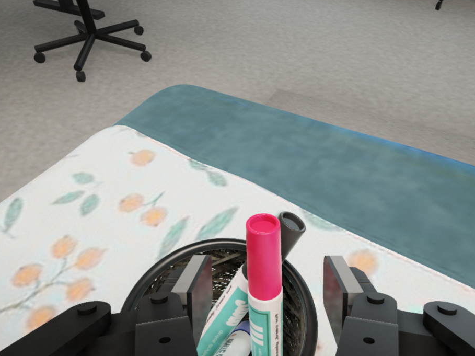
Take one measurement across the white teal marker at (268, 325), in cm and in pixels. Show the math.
Real size ≈ 1.6 cm
Endpoints: (249, 327), (282, 325)
Size in pixels = sqrt((282 - 249)^2 + (327 - 325)^2) = 33 px
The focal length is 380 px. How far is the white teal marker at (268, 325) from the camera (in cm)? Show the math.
Depth = focal length * real size / size in pixels = 380 * 1.6 / 33 = 18.4 cm
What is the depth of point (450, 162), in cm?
38.6
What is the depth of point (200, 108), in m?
0.45
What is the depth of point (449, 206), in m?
0.34
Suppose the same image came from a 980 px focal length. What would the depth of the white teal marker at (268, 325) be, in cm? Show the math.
Depth = focal length * real size / size in pixels = 980 * 1.6 / 33 = 47.5 cm
